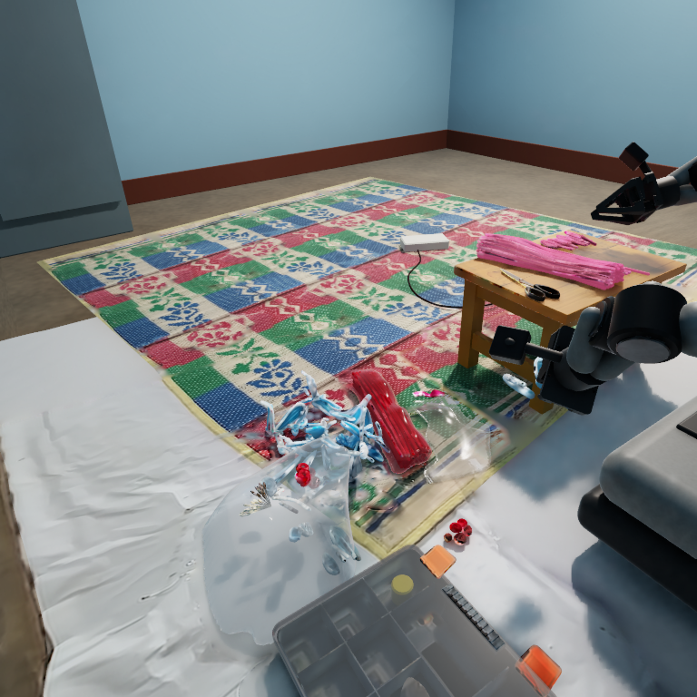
distance from camera to the artificial flower at pixel [363, 455]? -> About 92 centimetres
Is the clear plastic sleeve at pixel [444, 419] more remote from the camera than the spot at [654, 221]? Yes or no? -> No
closer one? the spot at [4, 524] / the spot at [4, 597] -> The spot at [4, 597]
Which object has the greater depth, the spot at [596, 487] or the spot at [302, 442]? -> The spot at [302, 442]
Which is closer: the spot at [547, 212], the spot at [525, 370]? -> The spot at [525, 370]
